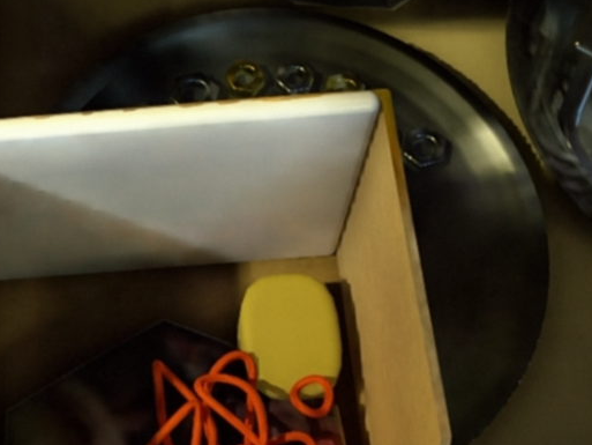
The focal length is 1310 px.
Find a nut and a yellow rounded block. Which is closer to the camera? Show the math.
Nut: at (190, 82), depth ≈ 32.8 cm
Yellow rounded block: at (287, 317), depth ≈ 26.9 cm
Depths: 26.9 < 32.8
Closer: yellow rounded block
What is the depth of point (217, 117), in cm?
22.4
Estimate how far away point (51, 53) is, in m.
0.340
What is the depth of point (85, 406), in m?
0.265
